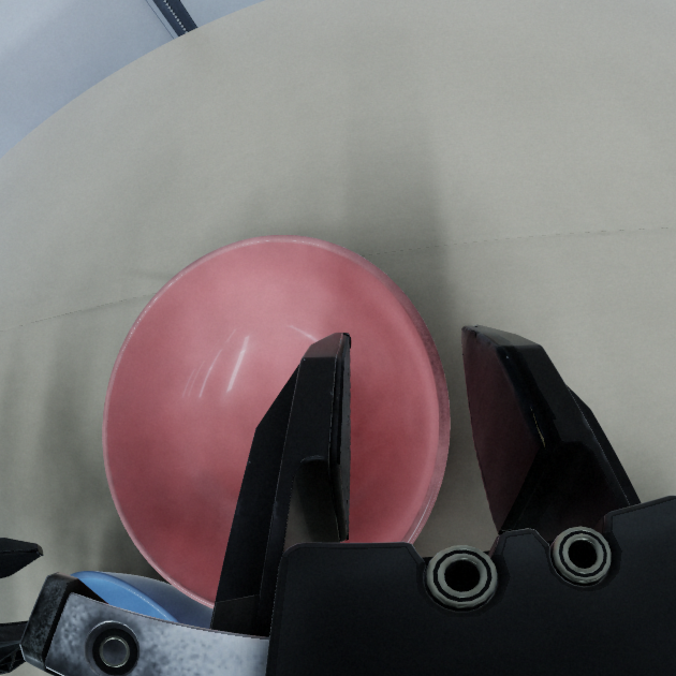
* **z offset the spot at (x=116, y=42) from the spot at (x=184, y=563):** 34.8 centimetres
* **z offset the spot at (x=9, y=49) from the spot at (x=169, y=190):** 12.5 centimetres
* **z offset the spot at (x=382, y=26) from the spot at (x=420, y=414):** 12.3 centimetres
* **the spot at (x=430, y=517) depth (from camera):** 14.5 centimetres
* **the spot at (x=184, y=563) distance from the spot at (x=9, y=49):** 85.3 centimetres
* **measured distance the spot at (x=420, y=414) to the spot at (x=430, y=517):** 4.9 centimetres
